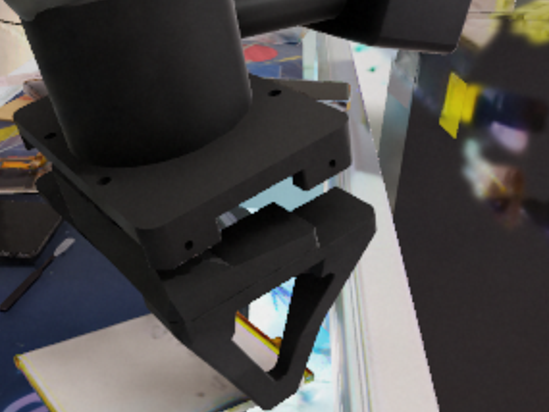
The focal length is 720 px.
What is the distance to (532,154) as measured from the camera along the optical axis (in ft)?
4.825

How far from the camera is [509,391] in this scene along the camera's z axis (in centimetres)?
170.2

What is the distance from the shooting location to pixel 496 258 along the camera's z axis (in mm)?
1565

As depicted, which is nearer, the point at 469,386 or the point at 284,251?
the point at 284,251

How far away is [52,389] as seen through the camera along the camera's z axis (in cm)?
23.3

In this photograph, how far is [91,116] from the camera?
18.4 cm

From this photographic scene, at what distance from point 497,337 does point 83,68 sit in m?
1.596

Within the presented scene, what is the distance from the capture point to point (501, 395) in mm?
1708

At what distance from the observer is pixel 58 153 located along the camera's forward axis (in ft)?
0.674

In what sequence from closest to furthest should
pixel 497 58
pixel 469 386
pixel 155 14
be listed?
pixel 155 14 < pixel 497 58 < pixel 469 386

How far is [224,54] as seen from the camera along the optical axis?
189 millimetres

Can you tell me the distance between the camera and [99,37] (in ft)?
0.557

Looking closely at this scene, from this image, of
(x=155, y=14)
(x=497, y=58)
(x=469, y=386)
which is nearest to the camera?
(x=155, y=14)

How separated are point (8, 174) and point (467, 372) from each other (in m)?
1.380

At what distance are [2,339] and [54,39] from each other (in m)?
0.218

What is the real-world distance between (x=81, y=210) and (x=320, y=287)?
7.5 centimetres

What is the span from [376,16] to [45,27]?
0.331 feet

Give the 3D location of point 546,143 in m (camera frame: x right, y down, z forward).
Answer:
(0.511, -0.116, 1.461)

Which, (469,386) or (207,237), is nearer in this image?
(207,237)

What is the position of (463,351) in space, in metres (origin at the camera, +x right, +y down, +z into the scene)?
(0.418, 0.328, 1.662)

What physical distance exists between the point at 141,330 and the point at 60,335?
10.0 cm

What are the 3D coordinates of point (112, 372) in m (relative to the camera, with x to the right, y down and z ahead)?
(-0.057, 0.059, 0.245)
